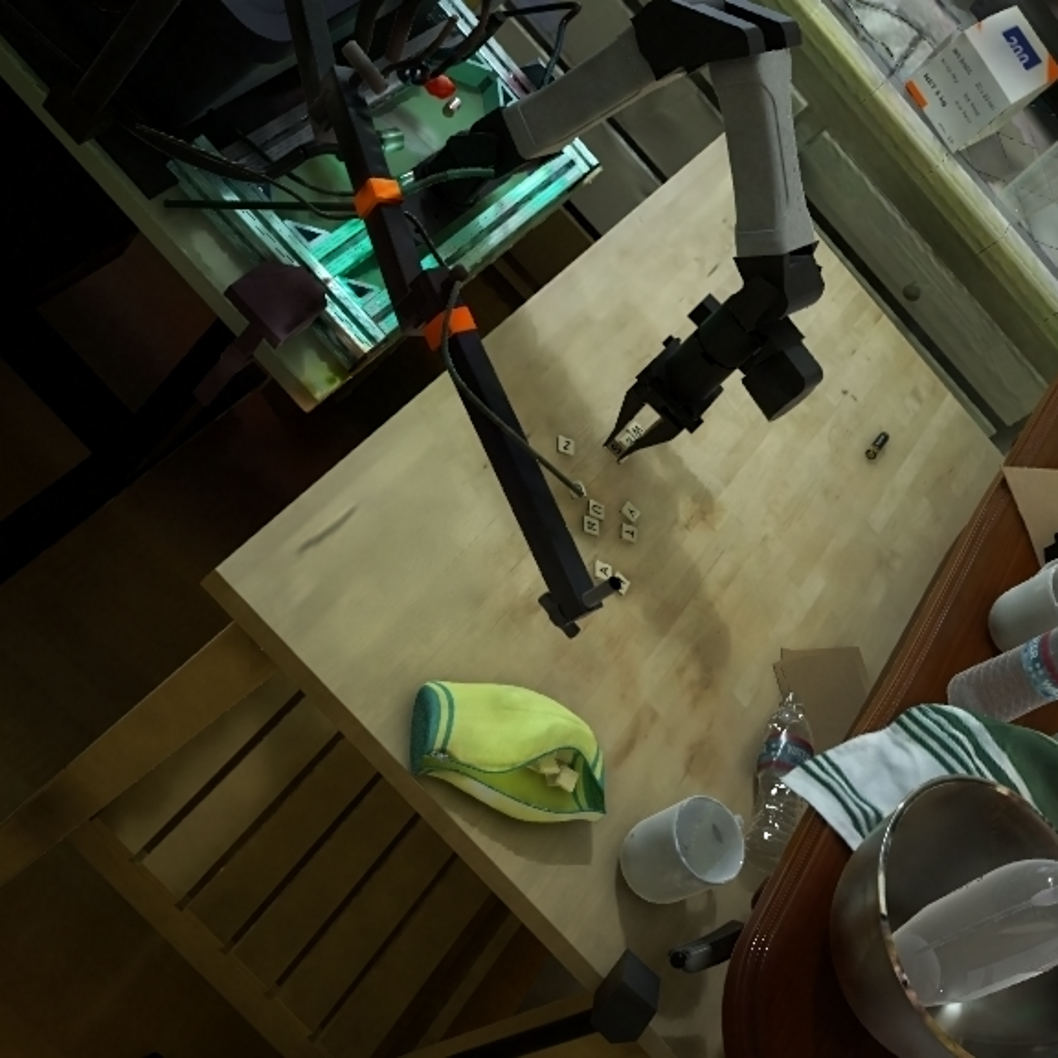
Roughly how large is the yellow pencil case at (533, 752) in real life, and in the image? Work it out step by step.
True size ≈ 18.0 cm
Endpoints: (409, 748), (602, 755)
Size in pixels = √((602 - 409)² + (755 - 748)²) = 193 px
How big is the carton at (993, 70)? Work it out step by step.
True size ≈ 22.7 cm
Endpoints: (927, 116), (1039, 40)
Size in pixels = √((1039 - 927)² + (116 - 40)²) = 135 px
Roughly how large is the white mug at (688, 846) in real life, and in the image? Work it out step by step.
True size ≈ 11.7 cm
Endpoints: (622, 871), (743, 827)
Size in pixels = √((743 - 622)² + (871 - 827)²) = 129 px
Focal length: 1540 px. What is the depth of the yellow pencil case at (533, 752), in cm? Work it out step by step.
Depth = focal length × true size / size in pixels = 1540 × 18.0 / 193 = 143.6 cm
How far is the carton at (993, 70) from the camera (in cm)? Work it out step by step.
Depth = focal length × true size / size in pixels = 1540 × 22.7 / 135 = 258.9 cm
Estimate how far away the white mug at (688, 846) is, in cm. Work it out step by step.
Depth = focal length × true size / size in pixels = 1540 × 11.7 / 129 = 139.7 cm
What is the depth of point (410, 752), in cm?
133.3
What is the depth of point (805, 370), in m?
1.48
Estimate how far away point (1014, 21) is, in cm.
245.2
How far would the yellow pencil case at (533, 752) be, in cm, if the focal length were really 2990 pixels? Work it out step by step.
Depth = focal length × true size / size in pixels = 2990 × 18.0 / 193 = 278.9 cm
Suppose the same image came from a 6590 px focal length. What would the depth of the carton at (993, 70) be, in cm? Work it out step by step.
Depth = focal length × true size / size in pixels = 6590 × 22.7 / 135 = 1108.1 cm
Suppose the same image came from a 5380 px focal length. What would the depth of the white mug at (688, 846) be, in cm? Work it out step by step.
Depth = focal length × true size / size in pixels = 5380 × 11.7 / 129 = 488.0 cm
